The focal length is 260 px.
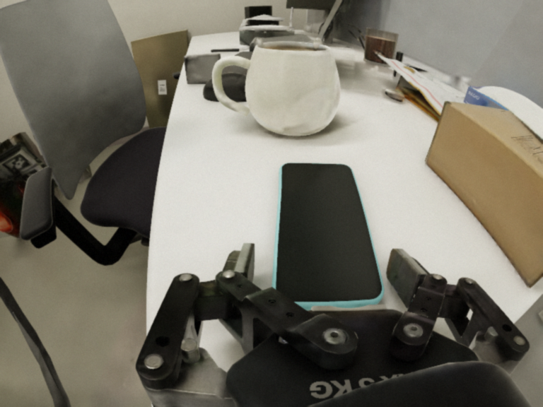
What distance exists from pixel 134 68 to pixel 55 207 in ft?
1.896

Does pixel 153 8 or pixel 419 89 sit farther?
pixel 153 8

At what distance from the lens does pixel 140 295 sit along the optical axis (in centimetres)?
90.1

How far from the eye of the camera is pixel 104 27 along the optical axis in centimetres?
56.8

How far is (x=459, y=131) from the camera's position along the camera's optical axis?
19.9 cm

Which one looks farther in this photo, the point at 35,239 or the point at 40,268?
the point at 40,268

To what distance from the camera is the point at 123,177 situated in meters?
0.668

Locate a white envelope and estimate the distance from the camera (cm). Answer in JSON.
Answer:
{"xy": [528, 110], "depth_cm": 21.0}

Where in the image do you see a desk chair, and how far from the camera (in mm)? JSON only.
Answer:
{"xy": [50, 49], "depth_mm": 422}

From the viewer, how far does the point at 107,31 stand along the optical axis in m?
0.584

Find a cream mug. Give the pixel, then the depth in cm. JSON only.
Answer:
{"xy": [308, 95], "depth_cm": 24.8}

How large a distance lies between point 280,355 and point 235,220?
13.9 cm

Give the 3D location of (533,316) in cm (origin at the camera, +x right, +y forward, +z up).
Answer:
(72.6, 39.7, -31.2)

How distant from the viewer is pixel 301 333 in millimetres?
66

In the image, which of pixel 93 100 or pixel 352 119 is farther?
pixel 93 100

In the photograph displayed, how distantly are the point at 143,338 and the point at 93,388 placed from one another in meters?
0.293

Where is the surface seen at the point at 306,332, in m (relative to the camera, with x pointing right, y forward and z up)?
(0.010, 0.066, -0.036)

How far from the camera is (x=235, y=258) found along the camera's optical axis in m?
0.134

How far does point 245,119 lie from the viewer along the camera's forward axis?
0.336 metres

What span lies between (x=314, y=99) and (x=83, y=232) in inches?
22.21
